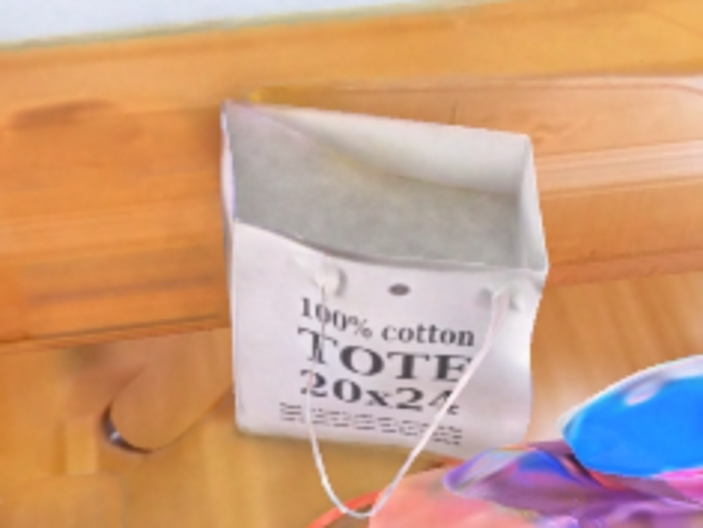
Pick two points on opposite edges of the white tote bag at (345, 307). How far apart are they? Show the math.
Actual span ≈ 20.3 cm
Endpoints: (229, 307), (538, 307)
Span in the image = 538 − 229 = 309 px
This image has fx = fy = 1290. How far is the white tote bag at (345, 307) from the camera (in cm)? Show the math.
Distance = focal length × actual span ÷ span in the image = 1290 × 20.3 ÷ 309 = 84.7 cm
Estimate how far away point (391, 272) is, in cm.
78.0
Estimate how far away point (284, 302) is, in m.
0.84
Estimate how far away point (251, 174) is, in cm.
90.7
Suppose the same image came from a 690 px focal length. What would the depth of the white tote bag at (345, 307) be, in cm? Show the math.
Distance = focal length × actual span ÷ span in the image = 690 × 20.3 ÷ 309 = 45.3 cm
